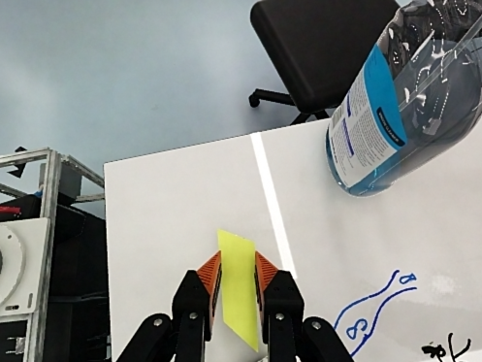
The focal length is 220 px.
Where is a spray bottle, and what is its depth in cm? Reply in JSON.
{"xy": [440, 94], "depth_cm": 13.7}
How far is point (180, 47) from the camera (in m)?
1.401
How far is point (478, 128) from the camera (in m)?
0.284
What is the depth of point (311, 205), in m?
0.262
